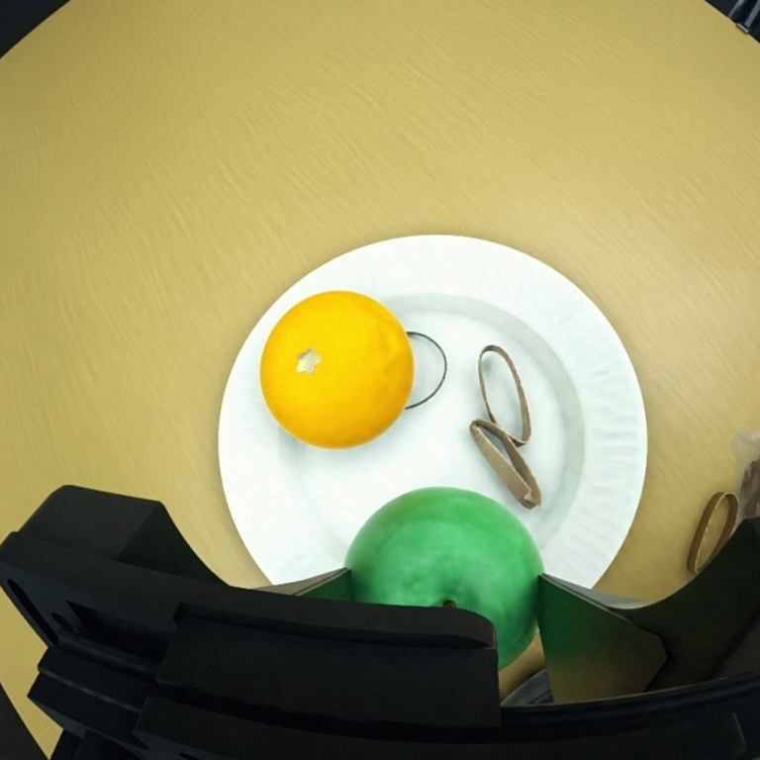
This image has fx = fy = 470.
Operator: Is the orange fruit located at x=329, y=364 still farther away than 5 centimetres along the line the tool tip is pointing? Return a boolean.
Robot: true
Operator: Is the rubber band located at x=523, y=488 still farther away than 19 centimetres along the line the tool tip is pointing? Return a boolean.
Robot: false
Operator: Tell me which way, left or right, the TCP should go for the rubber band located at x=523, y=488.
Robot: right
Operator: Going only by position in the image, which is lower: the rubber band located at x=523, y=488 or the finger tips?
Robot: the finger tips
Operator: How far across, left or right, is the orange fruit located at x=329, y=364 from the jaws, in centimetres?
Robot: left 4.8
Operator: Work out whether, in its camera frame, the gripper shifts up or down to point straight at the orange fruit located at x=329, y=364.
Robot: up
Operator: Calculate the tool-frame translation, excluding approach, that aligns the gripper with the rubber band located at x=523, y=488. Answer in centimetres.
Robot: right 4.0, then down 2.3
